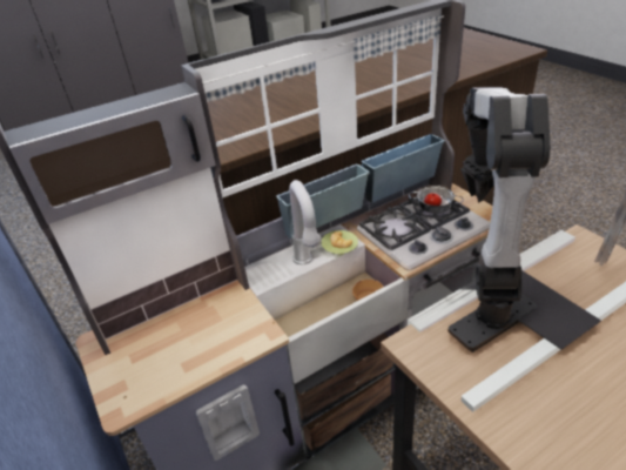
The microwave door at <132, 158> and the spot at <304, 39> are 436 mm apart.
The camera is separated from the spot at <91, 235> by 987 mm.
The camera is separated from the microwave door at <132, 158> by 915 mm.
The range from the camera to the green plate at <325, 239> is 1333 mm.
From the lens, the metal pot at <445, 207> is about 1333 mm away.
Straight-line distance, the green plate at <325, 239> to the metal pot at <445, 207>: 330 mm.
